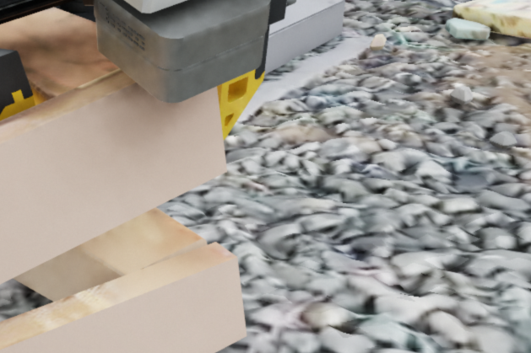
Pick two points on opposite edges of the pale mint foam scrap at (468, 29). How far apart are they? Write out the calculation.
True size ≈ 4.5 cm
Opposite edges: (445, 25), (489, 34)
Size in the image = √((489 - 445)² + (34 - 25)²) = 45 px
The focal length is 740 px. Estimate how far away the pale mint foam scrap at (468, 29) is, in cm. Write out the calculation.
Depth = focal length × true size / size in the image = 740 × 4.5 / 45 = 74.0 cm
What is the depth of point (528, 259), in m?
0.410
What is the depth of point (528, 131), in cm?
55.8
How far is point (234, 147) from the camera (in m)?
0.530
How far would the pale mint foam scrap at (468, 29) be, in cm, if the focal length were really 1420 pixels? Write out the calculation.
Depth = focal length × true size / size in the image = 1420 × 4.5 / 45 = 142.0 cm
